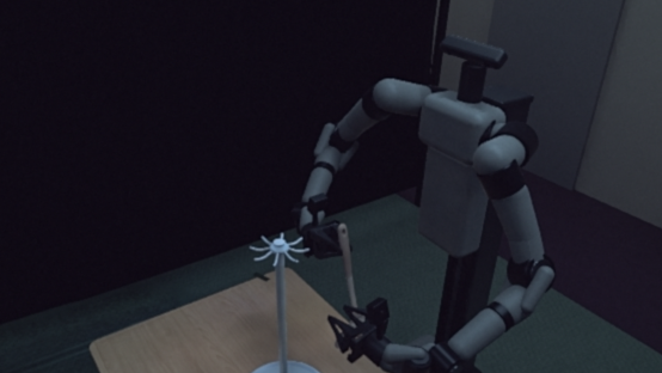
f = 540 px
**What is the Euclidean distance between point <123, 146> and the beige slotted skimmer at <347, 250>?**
1.23 m.

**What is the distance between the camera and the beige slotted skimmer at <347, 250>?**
1.21 m.

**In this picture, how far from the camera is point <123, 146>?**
2.08 m.

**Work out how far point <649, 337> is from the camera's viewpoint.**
2.37 m.

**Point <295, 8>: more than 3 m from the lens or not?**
No.

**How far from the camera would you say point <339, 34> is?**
2.42 m.

